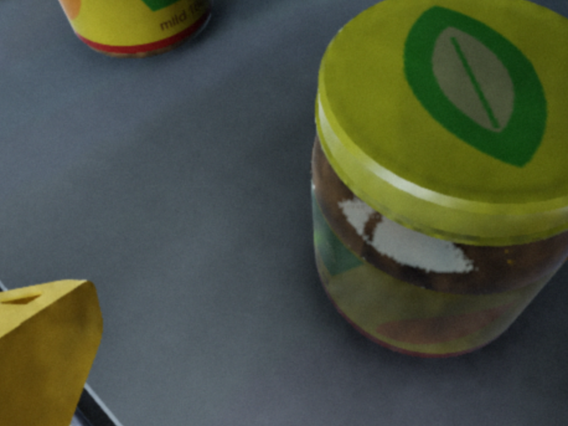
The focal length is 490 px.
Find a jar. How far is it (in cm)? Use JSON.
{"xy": [511, 93], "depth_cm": 9.6}
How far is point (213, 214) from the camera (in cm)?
17.4
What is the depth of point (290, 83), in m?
0.215
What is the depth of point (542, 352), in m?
0.143
